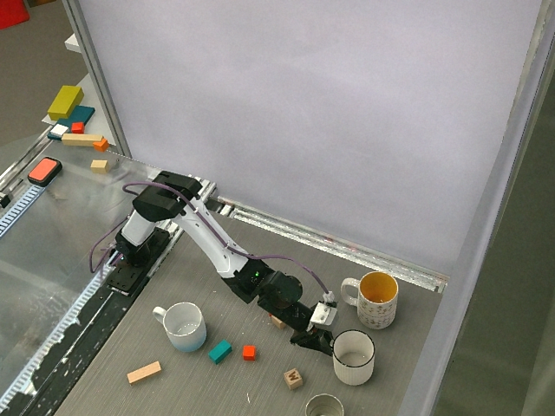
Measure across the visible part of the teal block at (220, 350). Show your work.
Actual size ~ 5.3 cm
Opposite edges: (212, 360), (228, 343)
Apparent size = sqrt((228 - 212)**2 + (360 - 343)**2) = 23 px
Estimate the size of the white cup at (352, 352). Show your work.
Actual size ~ 11.8 cm
Opposite edges: (346, 331), (362, 383)
Apparent size = sqrt((362 - 346)**2 + (383 - 331)**2) = 54 px
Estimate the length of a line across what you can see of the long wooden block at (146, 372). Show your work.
Actual size ~ 7.5 cm
Opposite edges: (128, 380), (160, 366)
Apparent size = sqrt((160 - 128)**2 + (380 - 366)**2) = 35 px
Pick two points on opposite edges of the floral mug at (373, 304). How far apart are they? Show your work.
Actual size ~ 13.3 cm
Opposite edges: (365, 274), (380, 328)
Apparent size = sqrt((380 - 365)**2 + (328 - 274)**2) = 56 px
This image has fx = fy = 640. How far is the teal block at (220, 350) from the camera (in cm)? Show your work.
Distance = focal length * actual size / apparent size = 640 * 5.3 / 23 = 147.5 cm
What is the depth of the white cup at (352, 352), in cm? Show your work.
Distance = focal length * actual size / apparent size = 640 * 11.8 / 54 = 139.9 cm
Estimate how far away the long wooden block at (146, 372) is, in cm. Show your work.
Distance = focal length * actual size / apparent size = 640 * 7.5 / 35 = 137.1 cm
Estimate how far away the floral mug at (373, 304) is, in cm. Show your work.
Distance = focal length * actual size / apparent size = 640 * 13.3 / 56 = 152.0 cm
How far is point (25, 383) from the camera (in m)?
1.468
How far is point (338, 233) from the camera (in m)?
1.728
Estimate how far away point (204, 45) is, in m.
1.433
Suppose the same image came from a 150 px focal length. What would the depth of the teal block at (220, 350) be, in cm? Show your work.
Distance = focal length * actual size / apparent size = 150 * 5.3 / 23 = 34.6 cm
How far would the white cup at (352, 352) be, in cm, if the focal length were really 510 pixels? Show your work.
Distance = focal length * actual size / apparent size = 510 * 11.8 / 54 = 111.4 cm
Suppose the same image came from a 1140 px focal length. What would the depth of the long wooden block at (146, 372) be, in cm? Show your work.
Distance = focal length * actual size / apparent size = 1140 * 7.5 / 35 = 244.3 cm
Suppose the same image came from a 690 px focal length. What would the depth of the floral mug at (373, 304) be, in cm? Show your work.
Distance = focal length * actual size / apparent size = 690 * 13.3 / 56 = 163.9 cm
